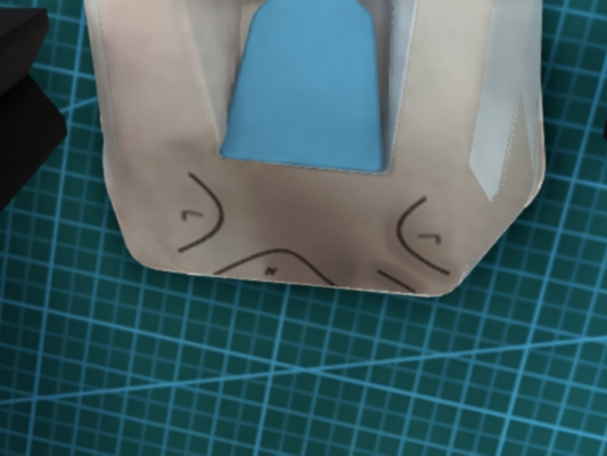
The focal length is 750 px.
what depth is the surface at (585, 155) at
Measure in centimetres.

I'd estimate 14.2 cm.

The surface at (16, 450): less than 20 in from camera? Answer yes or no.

yes

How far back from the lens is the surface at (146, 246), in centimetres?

Estimated at 14.0 cm.

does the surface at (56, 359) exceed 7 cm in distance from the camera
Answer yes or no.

yes

